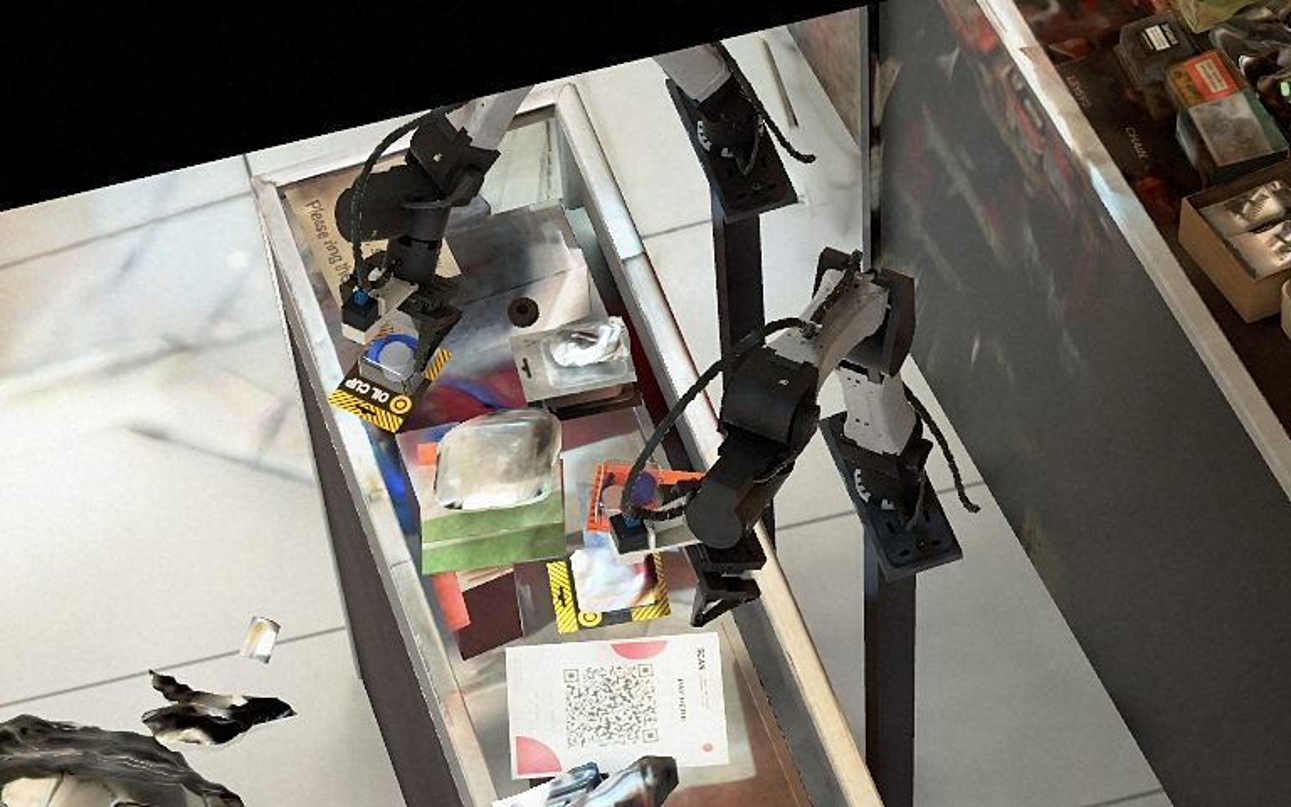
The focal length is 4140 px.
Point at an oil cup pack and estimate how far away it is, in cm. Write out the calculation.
Position in the image: (382, 369)
Endpoints: (359, 356), (419, 398)
Span in pixels = sqrt((419 - 359)**2 + (398 - 356)**2) = 73 px
Actual span ~ 7.9 cm
Depth = focal length * actual span / span in pixels = 4140 * 7.9 / 73 = 448.0 cm
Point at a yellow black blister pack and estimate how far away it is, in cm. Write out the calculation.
Position in the image: (599, 580)
Endpoints: (553, 594), (663, 576)
Span in pixels = sqrt((663 - 553)**2 + (594 - 576)**2) = 111 px
Actual span ~ 11.8 cm
Depth = focal length * actual span / span in pixels = 4140 * 11.8 / 111 = 440.1 cm
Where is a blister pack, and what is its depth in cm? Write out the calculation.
Position in the image: (476, 469)
Endpoints: (420, 483), (559, 461)
Span in pixels = sqrt((559 - 420)**2 + (483 - 461)**2) = 141 px
Actual span ~ 14.9 cm
Depth = focal length * actual span / span in pixels = 4140 * 14.9 / 141 = 437.5 cm
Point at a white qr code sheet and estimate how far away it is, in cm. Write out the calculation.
Position in the image: (629, 718)
Endpoints: (509, 713), (722, 698)
Span in pixels = sqrt((722 - 509)**2 + (713 - 698)**2) = 214 px
Actual span ~ 21.9 cm
Depth = focal length * actual span / span in pixels = 4140 * 21.9 / 214 = 423.7 cm
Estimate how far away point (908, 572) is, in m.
4.329
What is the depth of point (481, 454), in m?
4.320
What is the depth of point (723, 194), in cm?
460.8
